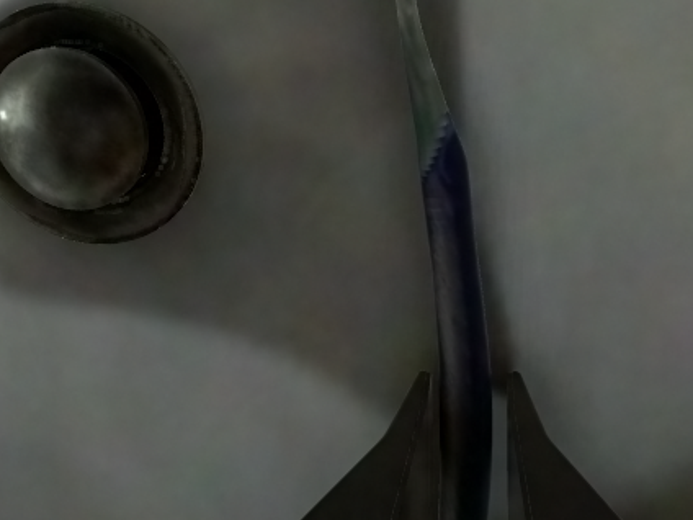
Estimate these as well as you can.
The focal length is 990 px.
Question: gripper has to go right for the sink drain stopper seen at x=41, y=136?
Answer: no

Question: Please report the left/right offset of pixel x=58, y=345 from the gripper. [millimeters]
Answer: Should be 103 millimeters left.

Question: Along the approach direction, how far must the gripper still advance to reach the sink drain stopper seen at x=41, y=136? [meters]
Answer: Close to 0.017 meters.

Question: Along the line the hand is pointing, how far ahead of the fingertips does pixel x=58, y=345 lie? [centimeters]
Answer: 2.8 centimeters from the fingertips.

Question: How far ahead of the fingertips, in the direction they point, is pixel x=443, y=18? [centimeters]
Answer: Pixel x=443, y=18 is 1.1 centimeters ahead.

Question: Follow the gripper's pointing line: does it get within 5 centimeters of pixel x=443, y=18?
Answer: no

